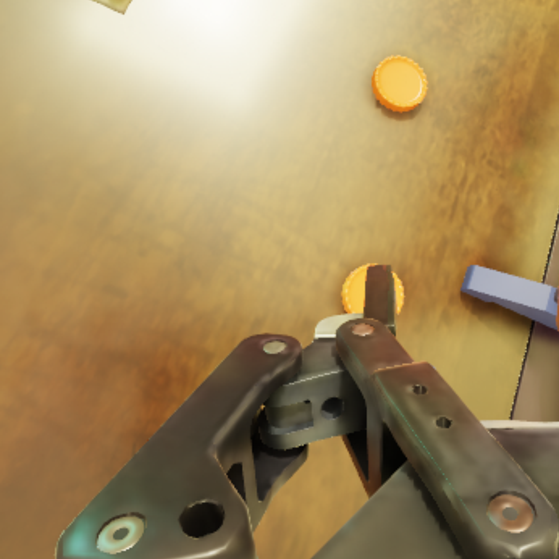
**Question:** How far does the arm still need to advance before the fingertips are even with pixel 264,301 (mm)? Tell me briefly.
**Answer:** Roughly 99 mm ahead of the tips.

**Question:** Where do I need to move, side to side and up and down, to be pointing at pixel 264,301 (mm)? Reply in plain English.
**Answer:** 83 mm to the left and 51 mm down in the end effector's frame.

